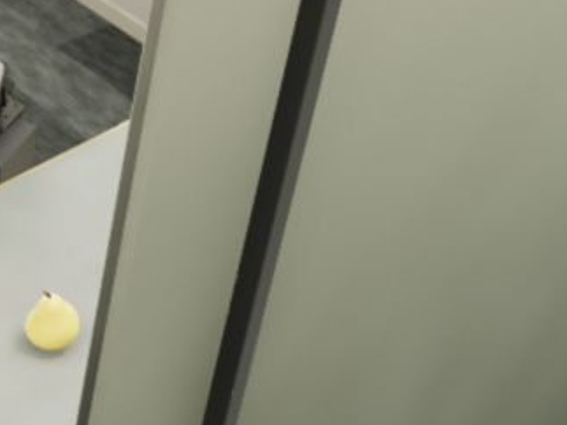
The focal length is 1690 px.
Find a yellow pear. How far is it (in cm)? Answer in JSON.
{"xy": [53, 325], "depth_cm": 230.9}
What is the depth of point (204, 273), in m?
1.504
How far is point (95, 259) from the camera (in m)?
2.524
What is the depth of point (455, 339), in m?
2.074
